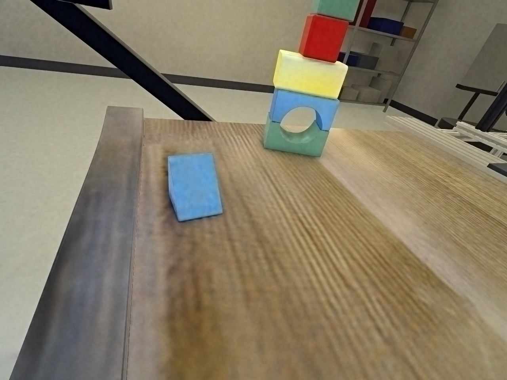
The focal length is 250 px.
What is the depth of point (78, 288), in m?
0.102
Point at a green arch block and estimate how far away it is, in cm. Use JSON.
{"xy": [311, 145], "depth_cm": 25.9}
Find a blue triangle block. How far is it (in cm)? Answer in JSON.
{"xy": [196, 175], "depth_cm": 16.1}
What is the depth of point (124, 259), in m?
0.117
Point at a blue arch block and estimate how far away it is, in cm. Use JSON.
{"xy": [324, 117], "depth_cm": 24.1}
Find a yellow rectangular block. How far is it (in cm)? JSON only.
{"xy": [313, 74], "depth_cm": 21.9}
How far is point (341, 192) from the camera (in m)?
0.217
